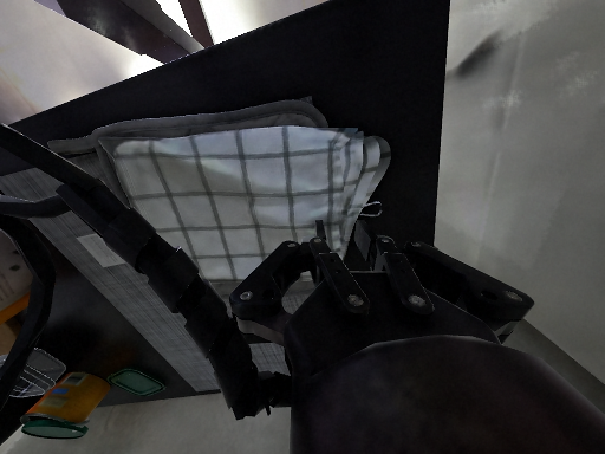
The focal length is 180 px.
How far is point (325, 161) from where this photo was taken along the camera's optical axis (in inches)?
6.04

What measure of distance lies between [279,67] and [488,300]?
19.6cm

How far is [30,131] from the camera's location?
16.1cm

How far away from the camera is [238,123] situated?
14.7cm

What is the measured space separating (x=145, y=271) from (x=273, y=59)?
16.8 cm

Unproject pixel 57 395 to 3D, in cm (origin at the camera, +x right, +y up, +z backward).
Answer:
(-42.8, -29.4, -30.7)

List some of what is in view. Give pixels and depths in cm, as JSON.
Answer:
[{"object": "grey cloth", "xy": [202, 125], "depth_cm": 14.8}, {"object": "can", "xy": [77, 393], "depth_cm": 31.8}, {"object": "round green lid", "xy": [53, 433], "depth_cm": 30.9}]

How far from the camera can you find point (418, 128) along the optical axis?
0.510 ft

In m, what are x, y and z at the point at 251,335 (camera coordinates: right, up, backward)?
(-0.024, -0.051, -0.083)

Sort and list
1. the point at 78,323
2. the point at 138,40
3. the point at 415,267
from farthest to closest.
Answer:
the point at 138,40 > the point at 78,323 > the point at 415,267

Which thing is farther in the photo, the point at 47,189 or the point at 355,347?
the point at 47,189

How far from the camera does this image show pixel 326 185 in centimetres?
16.2

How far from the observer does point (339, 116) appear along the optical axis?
152 mm

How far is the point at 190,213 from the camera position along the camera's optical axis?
17.6cm

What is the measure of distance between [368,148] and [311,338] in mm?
150

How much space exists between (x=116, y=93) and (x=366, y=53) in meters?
0.21

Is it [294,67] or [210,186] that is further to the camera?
[210,186]

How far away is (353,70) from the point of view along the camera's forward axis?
0.14m
